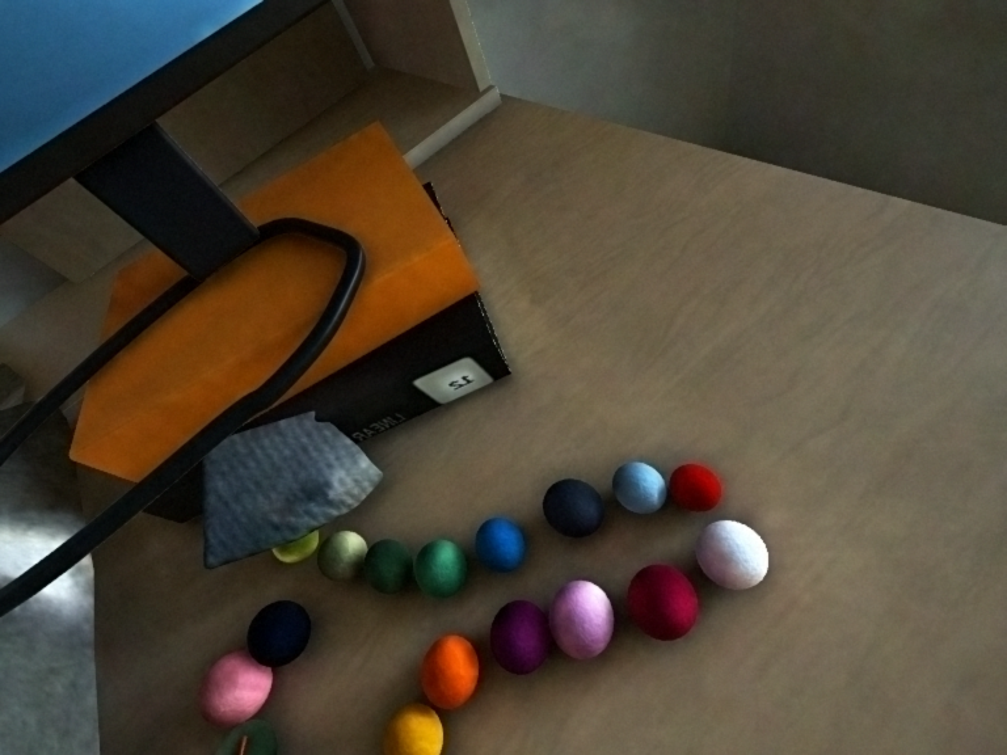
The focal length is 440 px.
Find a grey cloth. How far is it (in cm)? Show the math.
Pixel: (249, 498)
Edges: (261, 426), (299, 539)
Apparent span = sqrt((299 - 261)**2 + (539 - 426)**2) = 119 px
True span ~ 6.5 cm
Depth = focal length * true span / apparent span = 440 * 6.5 / 119 = 24.0 cm
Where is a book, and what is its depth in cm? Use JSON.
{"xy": [403, 380], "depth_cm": 24.8}
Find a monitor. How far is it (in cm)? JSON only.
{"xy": [53, 95], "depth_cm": 19.3}
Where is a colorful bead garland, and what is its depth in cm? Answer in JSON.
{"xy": [272, 627], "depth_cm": 20.5}
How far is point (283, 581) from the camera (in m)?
0.246
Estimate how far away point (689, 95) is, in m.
1.034
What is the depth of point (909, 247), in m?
0.236
